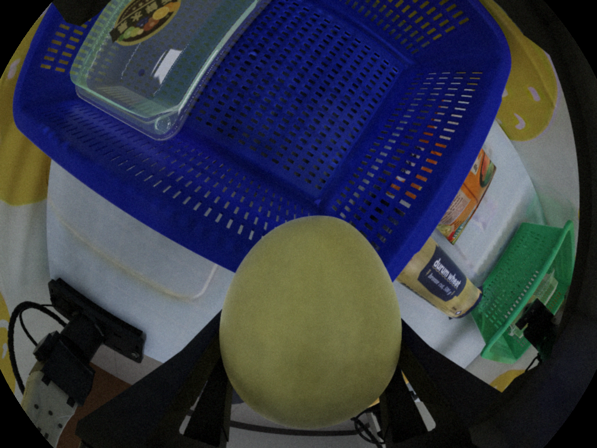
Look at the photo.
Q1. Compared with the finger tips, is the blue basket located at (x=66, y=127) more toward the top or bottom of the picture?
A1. The blue basket located at (x=66, y=127) is nearer the top of the picture than the finger tips.

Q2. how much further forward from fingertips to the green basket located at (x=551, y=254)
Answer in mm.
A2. I'd say 72 mm.

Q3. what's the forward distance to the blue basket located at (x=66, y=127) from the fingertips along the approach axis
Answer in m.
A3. 0.050 m from the fingertips.

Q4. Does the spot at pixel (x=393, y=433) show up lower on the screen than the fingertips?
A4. Yes.

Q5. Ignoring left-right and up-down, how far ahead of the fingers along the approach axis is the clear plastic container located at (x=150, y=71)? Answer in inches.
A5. 2.9 in.

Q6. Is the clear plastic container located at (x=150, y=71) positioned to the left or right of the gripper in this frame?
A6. Left!

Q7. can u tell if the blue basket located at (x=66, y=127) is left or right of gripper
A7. Left for the blue basket located at (x=66, y=127).

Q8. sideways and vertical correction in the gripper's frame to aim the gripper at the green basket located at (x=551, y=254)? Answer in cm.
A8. In the gripper's own frame, pointing the fingers straight at the green basket located at (x=551, y=254) calls for a shift of 36.0 cm right and 4.3 cm down.

